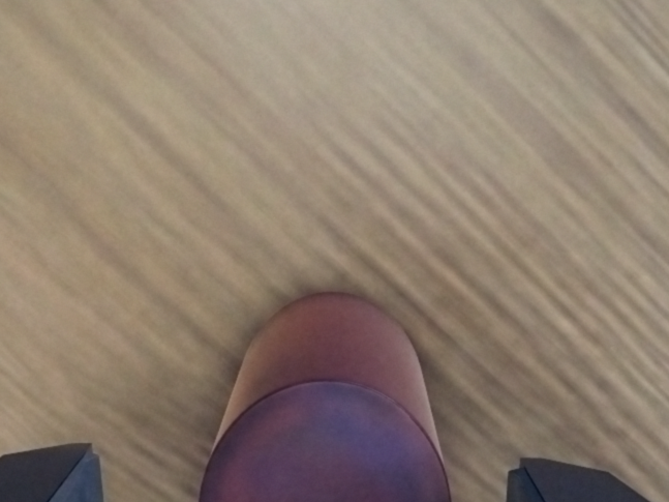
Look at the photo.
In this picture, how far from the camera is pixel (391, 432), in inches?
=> About 3.8 inches.
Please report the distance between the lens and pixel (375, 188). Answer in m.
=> About 0.130 metres.
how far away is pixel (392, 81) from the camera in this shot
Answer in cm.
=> About 12.6 centimetres.
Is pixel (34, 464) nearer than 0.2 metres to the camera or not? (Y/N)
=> Y.
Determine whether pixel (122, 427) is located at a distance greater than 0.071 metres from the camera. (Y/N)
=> Y.
